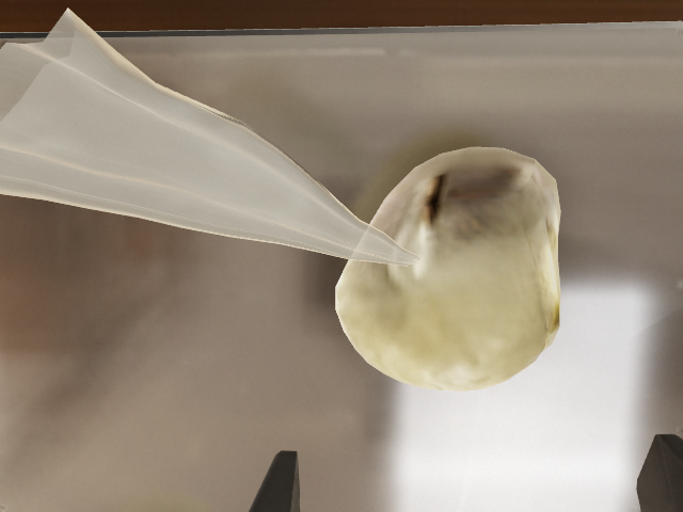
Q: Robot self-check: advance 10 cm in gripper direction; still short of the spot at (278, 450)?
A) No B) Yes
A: A
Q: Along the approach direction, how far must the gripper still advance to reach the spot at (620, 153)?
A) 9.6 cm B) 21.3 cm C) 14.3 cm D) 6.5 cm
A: A
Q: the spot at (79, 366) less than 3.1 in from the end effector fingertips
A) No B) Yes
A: A
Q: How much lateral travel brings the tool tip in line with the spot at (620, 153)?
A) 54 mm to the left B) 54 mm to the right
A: B
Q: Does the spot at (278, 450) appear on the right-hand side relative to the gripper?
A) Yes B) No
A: B
